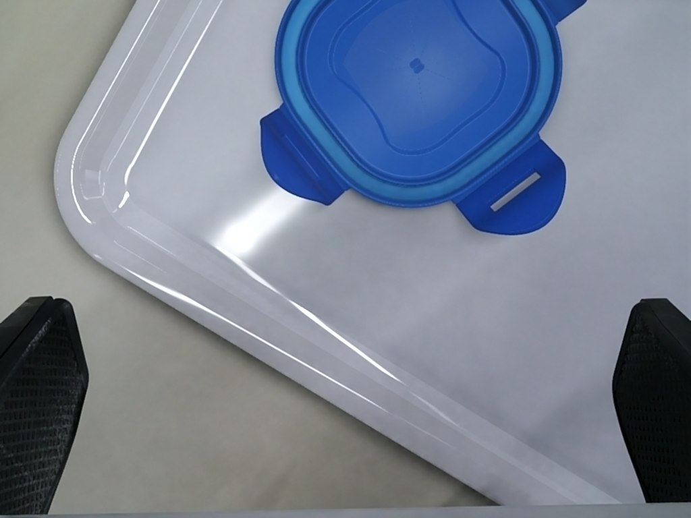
distance the point at (9,112) to the blue lid located at (449,76) ... 5.6 inches.
depth at the blue lid located at (449,76) ... 9.8 inches.
the point at (145,340) range from camera ... 10.8 inches.
